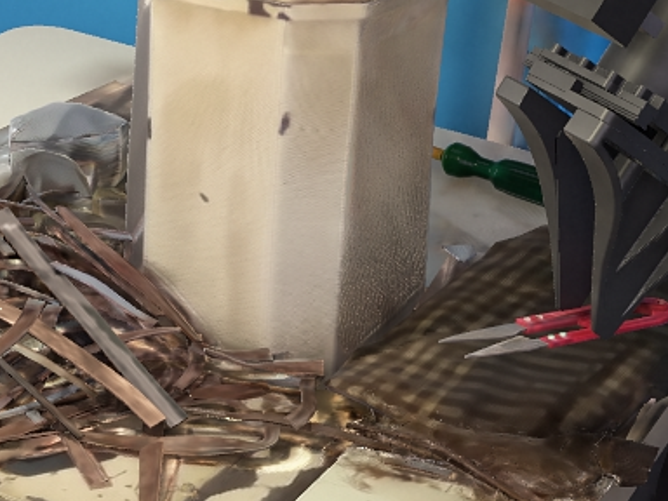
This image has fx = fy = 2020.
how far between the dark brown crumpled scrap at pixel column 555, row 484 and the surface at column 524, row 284 Roughly 195 millimeters
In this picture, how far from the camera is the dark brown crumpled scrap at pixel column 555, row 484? Roughly 921 millimeters
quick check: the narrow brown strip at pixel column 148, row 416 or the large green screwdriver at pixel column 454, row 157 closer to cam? The narrow brown strip
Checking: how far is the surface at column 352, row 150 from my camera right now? Roughly 968 millimeters
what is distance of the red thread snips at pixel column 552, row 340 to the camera Roughly 930 millimeters
